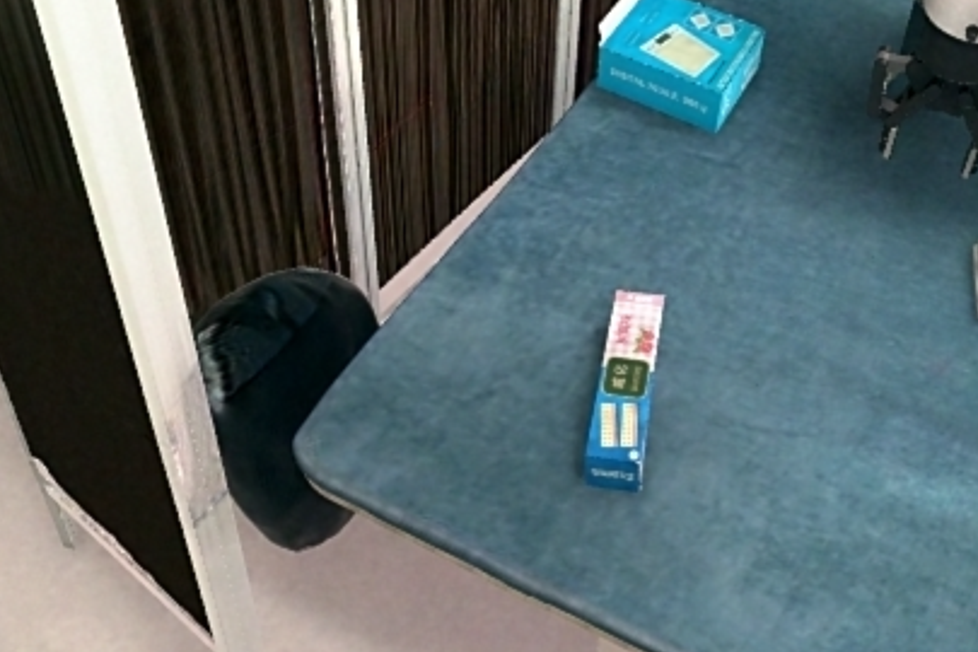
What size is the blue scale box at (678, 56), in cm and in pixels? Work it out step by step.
Actual span ~ 18.5 cm
Edge pixels: (601, 22), (745, 86)
Span in pixels = sqrt((745 - 601)**2 + (86 - 22)**2) = 158 px
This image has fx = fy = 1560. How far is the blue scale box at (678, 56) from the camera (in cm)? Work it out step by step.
Distance from the camera = focal length * actual span / span in pixels = 1560 * 18.5 / 158 = 182.7 cm
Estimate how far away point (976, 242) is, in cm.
171.0
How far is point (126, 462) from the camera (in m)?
1.721
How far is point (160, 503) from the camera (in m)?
1.712
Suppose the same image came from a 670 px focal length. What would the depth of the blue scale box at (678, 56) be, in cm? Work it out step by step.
Distance from the camera = focal length * actual span / span in pixels = 670 * 18.5 / 158 = 78.4 cm
